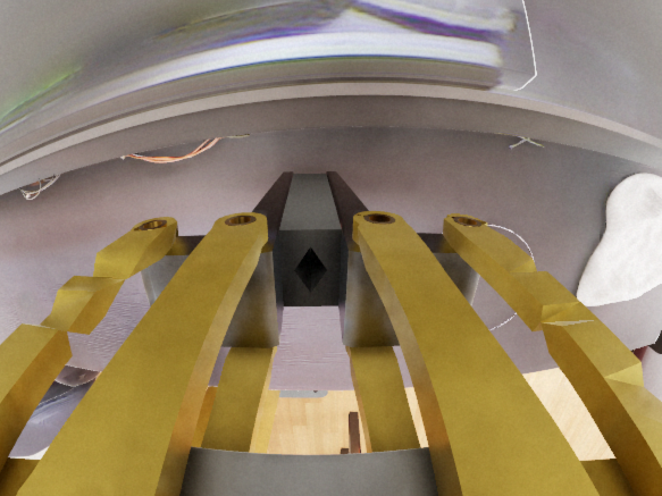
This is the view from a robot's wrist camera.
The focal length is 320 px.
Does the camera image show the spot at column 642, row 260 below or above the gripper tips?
Below

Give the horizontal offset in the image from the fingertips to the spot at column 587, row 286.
Right 20.7 centimeters

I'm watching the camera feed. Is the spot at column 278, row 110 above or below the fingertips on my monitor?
Above

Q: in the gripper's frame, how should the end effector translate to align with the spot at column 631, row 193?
Right 22.0 centimeters; up 2.3 centimeters

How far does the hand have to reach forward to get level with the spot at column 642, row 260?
Approx. 0.7 centimeters

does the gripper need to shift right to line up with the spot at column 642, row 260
Yes

